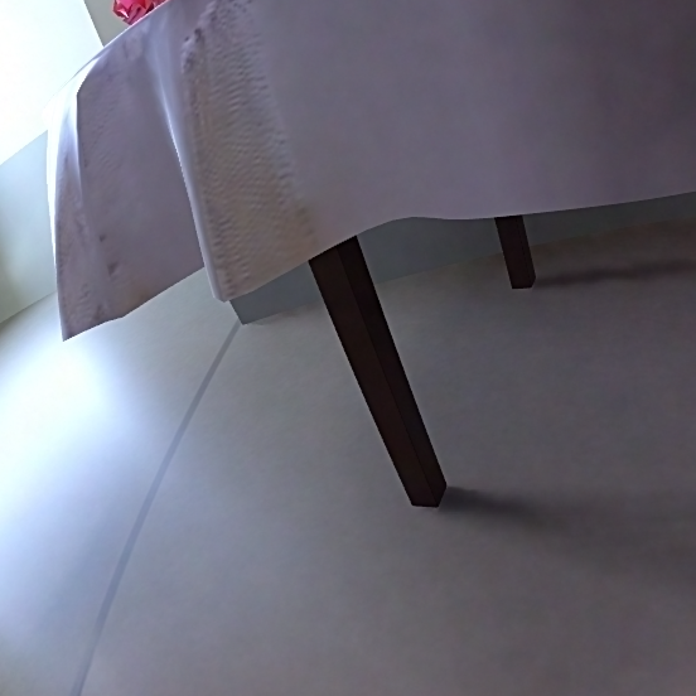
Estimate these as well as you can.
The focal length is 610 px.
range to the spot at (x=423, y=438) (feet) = 3.3
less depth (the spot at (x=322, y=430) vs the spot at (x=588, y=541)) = spot at (x=588, y=541)
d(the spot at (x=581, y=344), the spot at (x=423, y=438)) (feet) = 1.6
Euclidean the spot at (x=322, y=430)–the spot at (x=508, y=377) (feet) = 1.4
